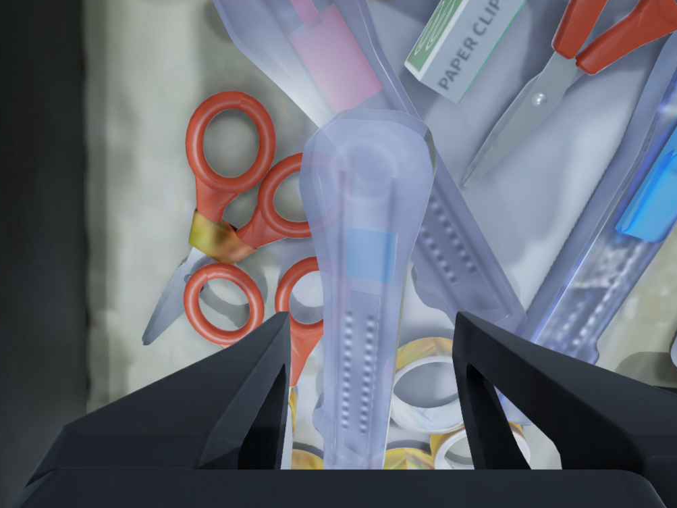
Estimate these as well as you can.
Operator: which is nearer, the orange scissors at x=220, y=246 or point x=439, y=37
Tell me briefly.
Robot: The closer one is point x=439, y=37.
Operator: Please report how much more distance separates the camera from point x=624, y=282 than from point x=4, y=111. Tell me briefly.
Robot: Point x=624, y=282 is farther by 5.8 centimeters.
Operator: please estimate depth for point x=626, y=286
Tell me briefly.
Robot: Point x=626, y=286 sits about 16.6 centimeters away.
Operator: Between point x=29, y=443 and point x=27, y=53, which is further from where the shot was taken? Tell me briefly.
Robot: Looks like point x=29, y=443.
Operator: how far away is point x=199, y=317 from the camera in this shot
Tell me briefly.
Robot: 16.7 centimeters, roughly.
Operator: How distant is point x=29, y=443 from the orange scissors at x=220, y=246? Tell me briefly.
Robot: It comes to 7.7 centimeters.
